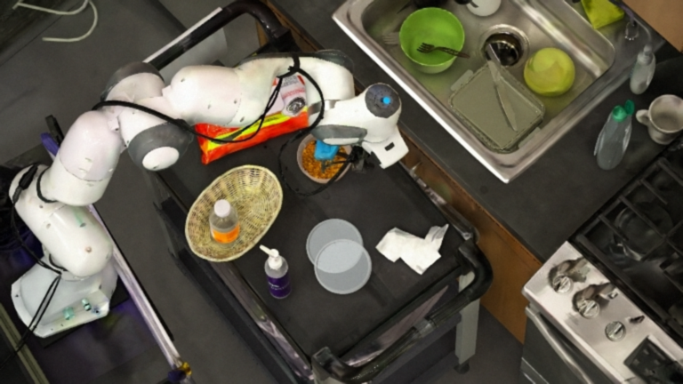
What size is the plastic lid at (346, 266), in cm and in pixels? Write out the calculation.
True span: about 11.9 cm
Opposite edges: (314, 266), (371, 266)
Span in the image = 371 - 314 = 57 px
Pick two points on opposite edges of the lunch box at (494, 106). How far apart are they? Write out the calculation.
True span: about 15.3 cm
Opposite edges: (473, 129), (519, 81)
Span in the image = sqrt((519 - 473)^2 + (129 - 81)^2) = 66 px
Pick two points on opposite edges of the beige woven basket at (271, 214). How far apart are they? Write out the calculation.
True span: about 23.9 cm
Opposite edges: (194, 253), (273, 173)
Span in the image = sqrt((273 - 194)^2 + (253 - 173)^2) = 112 px
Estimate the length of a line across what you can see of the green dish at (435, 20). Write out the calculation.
True span: about 14.4 cm
Opposite edges: (409, 61), (454, 16)
Span in the image = sqrt((454 - 409)^2 + (61 - 16)^2) = 64 px
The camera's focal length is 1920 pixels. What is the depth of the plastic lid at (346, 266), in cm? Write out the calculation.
Depth = focal length * true span / span in the image = 1920 * 11.9 / 57 = 400.8 cm
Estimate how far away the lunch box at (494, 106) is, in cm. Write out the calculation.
Depth = focal length * true span / span in the image = 1920 * 15.3 / 66 = 445.1 cm
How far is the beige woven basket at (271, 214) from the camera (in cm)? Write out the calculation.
Depth = focal length * true span / span in the image = 1920 * 23.9 / 112 = 409.7 cm
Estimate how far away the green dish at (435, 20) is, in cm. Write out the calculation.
Depth = focal length * true span / span in the image = 1920 * 14.4 / 64 = 432.0 cm
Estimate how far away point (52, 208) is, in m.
3.669
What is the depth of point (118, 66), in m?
5.125
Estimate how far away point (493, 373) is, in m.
4.778
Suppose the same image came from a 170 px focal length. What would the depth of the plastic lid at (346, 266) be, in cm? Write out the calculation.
Depth = focal length * true span / span in the image = 170 * 11.9 / 57 = 35.5 cm
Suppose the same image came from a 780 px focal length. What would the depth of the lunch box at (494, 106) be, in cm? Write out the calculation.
Depth = focal length * true span / span in the image = 780 * 15.3 / 66 = 180.8 cm
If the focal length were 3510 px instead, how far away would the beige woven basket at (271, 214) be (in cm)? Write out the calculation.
Depth = focal length * true span / span in the image = 3510 * 23.9 / 112 = 749.0 cm
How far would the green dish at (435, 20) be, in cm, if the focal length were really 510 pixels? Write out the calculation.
Depth = focal length * true span / span in the image = 510 * 14.4 / 64 = 114.8 cm
